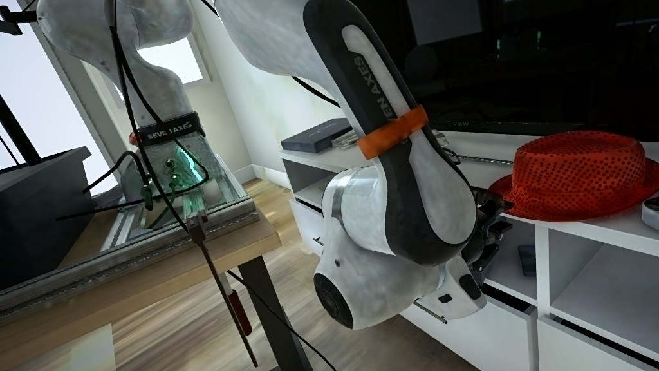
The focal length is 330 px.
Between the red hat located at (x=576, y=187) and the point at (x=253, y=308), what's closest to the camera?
the red hat located at (x=576, y=187)
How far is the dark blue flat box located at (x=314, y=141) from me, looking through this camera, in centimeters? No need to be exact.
125 centimetres
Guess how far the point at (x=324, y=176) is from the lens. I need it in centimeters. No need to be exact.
157 centimetres
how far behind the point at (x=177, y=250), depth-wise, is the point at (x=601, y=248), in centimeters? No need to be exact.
22 centimetres
